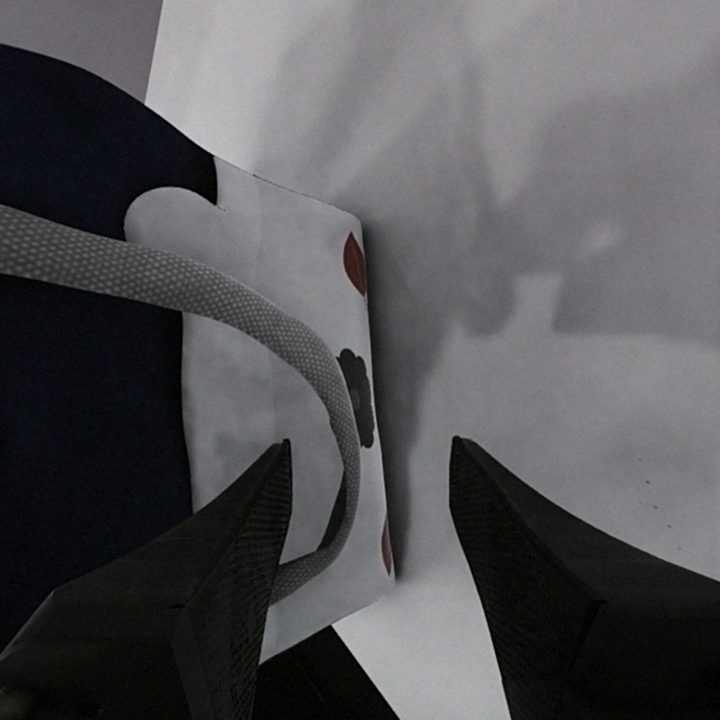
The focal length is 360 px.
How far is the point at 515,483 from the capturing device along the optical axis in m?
0.09

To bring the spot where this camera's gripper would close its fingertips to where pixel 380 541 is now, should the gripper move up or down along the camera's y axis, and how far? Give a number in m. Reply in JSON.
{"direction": "down", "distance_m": 0.066}

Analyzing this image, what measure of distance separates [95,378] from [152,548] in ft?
0.23

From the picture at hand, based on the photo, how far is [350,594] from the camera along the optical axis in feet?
0.62

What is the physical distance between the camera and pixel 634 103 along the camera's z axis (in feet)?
0.49

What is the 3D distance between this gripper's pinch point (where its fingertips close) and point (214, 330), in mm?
84

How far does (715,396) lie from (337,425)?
0.14 metres

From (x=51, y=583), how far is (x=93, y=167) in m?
0.12

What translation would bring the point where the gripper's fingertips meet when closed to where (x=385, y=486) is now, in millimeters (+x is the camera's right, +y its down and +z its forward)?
(13, 45, 110)

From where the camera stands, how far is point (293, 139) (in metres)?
0.29

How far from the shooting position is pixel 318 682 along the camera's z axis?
1.471 ft

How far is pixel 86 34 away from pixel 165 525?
1.18 metres

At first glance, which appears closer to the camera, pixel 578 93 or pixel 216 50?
pixel 578 93

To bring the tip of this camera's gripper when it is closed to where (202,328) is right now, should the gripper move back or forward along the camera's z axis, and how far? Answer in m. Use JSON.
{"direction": "forward", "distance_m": 0.025}

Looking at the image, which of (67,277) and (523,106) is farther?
(523,106)

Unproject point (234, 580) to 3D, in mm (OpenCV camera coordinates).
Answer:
(-24, 42, 68)

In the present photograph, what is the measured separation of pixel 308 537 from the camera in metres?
0.18

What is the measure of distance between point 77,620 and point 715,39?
245 millimetres

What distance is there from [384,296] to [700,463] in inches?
6.58

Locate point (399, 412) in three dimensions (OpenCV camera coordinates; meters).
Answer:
(0.025, 0.032, 0.221)

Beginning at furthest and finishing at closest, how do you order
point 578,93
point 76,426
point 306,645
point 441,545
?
point 306,645 → point 441,545 → point 578,93 → point 76,426

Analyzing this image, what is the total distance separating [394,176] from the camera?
0.741ft

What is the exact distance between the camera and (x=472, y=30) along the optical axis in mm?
195

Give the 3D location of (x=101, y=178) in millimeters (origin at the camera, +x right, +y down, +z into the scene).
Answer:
(-85, -60, 118)

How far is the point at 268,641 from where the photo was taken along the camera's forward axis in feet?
0.52

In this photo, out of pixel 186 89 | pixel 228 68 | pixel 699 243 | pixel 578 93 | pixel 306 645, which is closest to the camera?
pixel 699 243

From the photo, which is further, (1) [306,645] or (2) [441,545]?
(1) [306,645]
